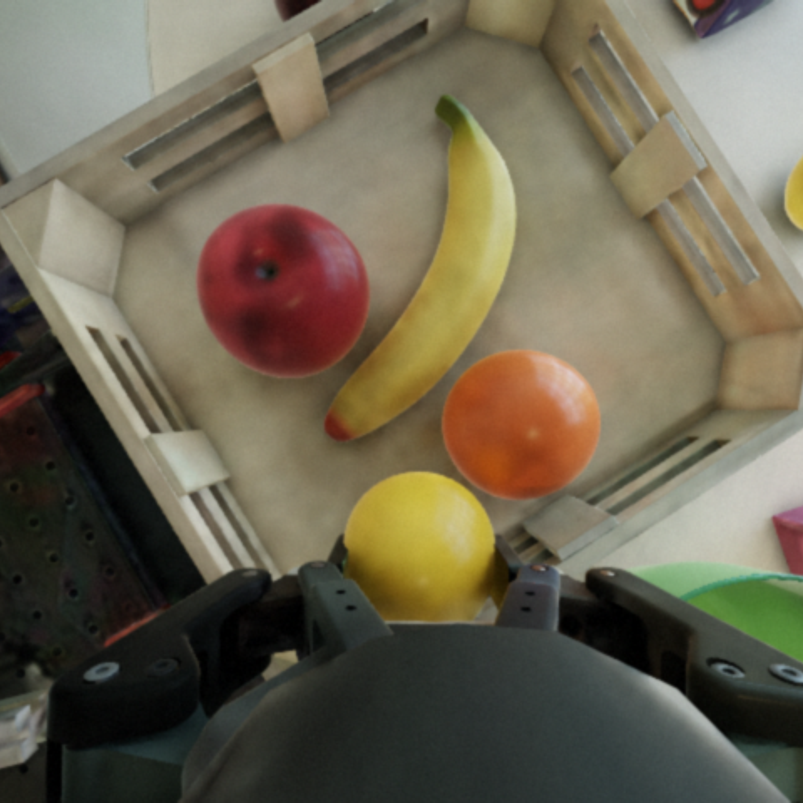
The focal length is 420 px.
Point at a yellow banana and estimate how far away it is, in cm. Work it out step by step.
Position in the image: (484, 176)
Edge pixels: (388, 421), (488, 138)
Apparent span = sqrt((488 - 388)**2 + (421 - 138)**2) = 300 px
Real span ~ 15.0 cm
Distance from the camera = focal length * real span / apparent span = 420 * 15.0 / 300 = 21.0 cm
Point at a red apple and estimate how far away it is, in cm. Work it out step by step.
Position in the image: (303, 303)
Edge pixels: (195, 291), (369, 291)
Apparent span = 369 - 195 = 174 px
Real span ~ 7.0 cm
Distance from the camera = focal length * real span / apparent span = 420 * 7.0 / 174 = 16.9 cm
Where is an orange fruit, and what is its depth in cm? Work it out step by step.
Position in the image: (497, 419)
Edge pixels: (442, 424), (600, 424)
Apparent span = 600 - 442 = 158 px
Real span ~ 6.6 cm
Distance from the camera = focal length * real span / apparent span = 420 * 6.6 / 158 = 17.5 cm
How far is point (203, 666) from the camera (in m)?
0.099
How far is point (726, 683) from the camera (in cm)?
7.4
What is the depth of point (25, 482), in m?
0.262
